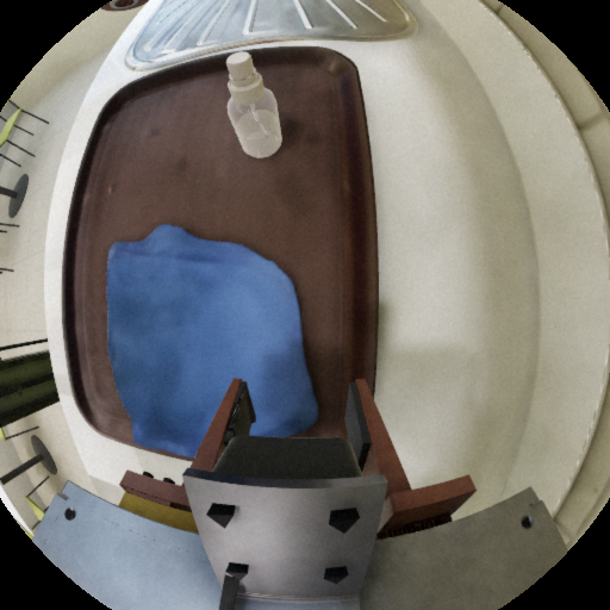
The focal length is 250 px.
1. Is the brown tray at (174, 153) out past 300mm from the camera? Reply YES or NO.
NO
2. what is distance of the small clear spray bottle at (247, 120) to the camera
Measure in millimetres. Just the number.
129
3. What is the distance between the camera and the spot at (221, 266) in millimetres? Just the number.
179
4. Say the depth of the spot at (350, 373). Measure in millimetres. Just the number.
182
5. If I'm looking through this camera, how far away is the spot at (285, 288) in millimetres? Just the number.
179
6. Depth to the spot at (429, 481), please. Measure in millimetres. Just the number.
197
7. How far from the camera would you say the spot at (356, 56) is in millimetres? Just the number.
181
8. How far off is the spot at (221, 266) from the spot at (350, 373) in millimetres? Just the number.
128
